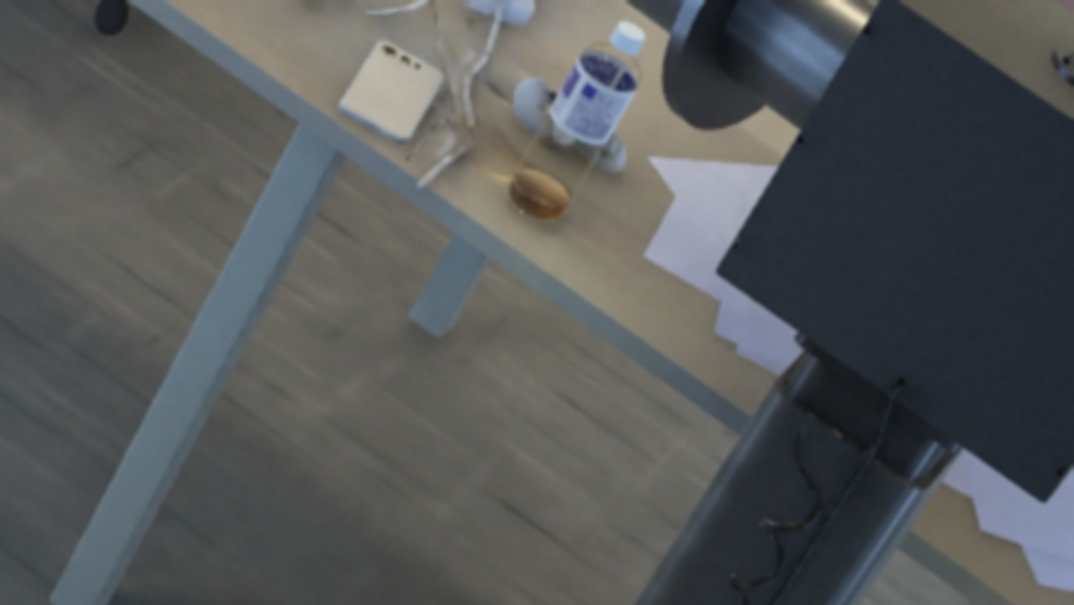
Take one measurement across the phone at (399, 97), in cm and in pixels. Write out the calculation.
Real size ≈ 7.5 cm
Opposite edges: (357, 73), (424, 111)
Apparent size = √((424 − 357)² + (111 − 73)²) = 77 px
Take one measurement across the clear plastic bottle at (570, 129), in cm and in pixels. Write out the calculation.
Real size ≈ 6.1 cm
Opposite edges: (546, 116), (602, 148)
Apparent size = √((602 − 546)² + (148 − 116)²) = 64 px
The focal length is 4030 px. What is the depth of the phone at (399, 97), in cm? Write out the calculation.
Distance from the camera = focal length × real size / apparent size = 4030 × 7.5 / 77 = 392.5 cm
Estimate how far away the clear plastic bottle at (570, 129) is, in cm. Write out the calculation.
Distance from the camera = focal length × real size / apparent size = 4030 × 6.1 / 64 = 384.1 cm
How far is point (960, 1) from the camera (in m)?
3.135
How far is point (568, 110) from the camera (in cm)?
383.1
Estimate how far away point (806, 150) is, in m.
3.163
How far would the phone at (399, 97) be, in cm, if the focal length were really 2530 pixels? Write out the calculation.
Distance from the camera = focal length × real size / apparent size = 2530 × 7.5 / 77 = 246.4 cm
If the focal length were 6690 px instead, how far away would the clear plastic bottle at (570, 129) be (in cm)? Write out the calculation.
Distance from the camera = focal length × real size / apparent size = 6690 × 6.1 / 64 = 637.6 cm
